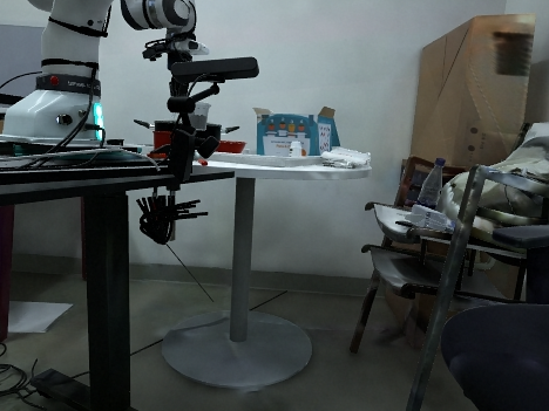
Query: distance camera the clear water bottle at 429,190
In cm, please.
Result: The distance between the lens and the clear water bottle at 429,190 is 132 centimeters.
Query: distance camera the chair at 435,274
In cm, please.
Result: The distance between the lens and the chair at 435,274 is 144 centimeters.
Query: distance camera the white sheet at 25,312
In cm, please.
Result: The distance between the lens and the white sheet at 25,312 is 182 centimeters.
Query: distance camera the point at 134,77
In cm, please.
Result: The distance between the lens and the point at 134,77 is 212 centimeters.
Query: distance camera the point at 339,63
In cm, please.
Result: The distance between the lens and the point at 339,63 is 206 centimeters.
